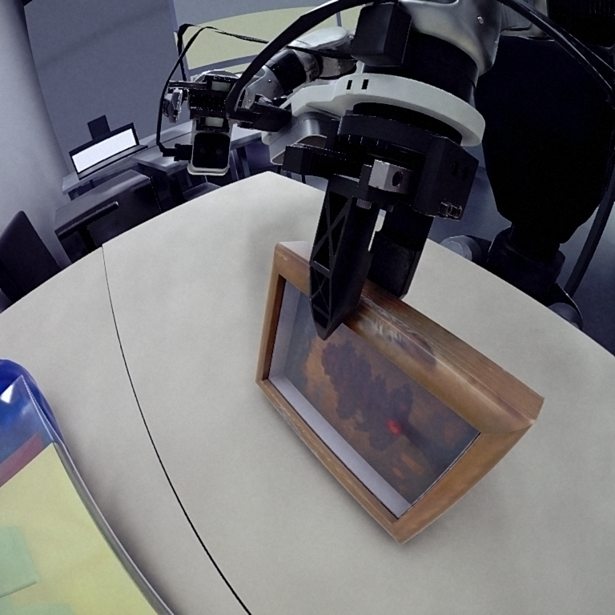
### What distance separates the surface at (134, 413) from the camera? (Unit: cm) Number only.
24.3

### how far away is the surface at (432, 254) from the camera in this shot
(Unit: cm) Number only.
36.6

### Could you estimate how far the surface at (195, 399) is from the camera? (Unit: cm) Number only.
25.2

